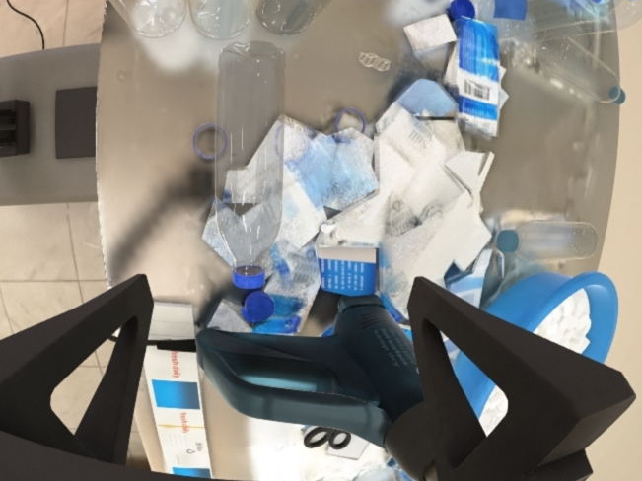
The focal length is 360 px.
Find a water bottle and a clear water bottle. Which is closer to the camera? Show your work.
Water bottle: at (510, 12), depth: about 27.9 cm
Clear water bottle: at (252, 80), depth: about 25.0 cm
Depths: 25.0 < 27.9
Closer to the camera: clear water bottle
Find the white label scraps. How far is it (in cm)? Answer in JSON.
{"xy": [400, 219], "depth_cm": 35.4}
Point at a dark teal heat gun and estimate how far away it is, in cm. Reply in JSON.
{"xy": [364, 356], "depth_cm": 28.2}
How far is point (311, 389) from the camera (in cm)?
28.6
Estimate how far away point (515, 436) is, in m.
0.055
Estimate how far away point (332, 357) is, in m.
0.291
